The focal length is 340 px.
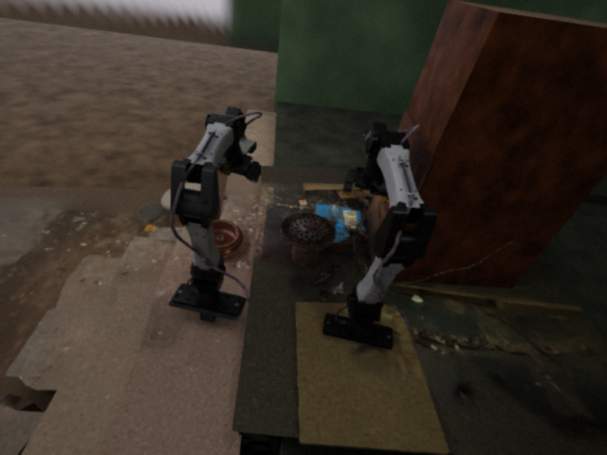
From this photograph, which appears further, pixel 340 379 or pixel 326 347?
pixel 326 347

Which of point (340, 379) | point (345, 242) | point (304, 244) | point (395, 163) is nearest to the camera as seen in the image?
point (395, 163)

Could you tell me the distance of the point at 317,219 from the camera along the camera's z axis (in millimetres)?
1208

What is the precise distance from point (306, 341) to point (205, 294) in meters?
0.313

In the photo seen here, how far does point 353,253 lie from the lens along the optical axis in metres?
1.288

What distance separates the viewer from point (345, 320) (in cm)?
100.1

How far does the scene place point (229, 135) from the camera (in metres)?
0.847

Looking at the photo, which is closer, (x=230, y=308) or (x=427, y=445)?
(x=427, y=445)

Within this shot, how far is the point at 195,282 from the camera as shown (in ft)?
3.175

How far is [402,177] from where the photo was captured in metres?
0.720

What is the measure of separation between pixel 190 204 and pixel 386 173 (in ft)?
1.433

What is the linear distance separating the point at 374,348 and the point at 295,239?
1.316 feet

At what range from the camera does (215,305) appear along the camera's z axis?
100.0 cm

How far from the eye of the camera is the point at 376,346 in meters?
0.956

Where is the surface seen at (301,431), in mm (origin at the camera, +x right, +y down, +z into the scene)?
(-5, 453, 758)

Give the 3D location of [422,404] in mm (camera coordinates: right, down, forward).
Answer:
(294, 437, 844)

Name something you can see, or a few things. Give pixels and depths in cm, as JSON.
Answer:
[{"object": "round slotted metal disc", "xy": [298, 223], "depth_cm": 116.3}, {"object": "wooden plank", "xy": [306, 188], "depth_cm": 155.7}, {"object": "tan cardboard sheet", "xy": [392, 382], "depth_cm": 87.9}]

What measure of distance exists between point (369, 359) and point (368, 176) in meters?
0.492
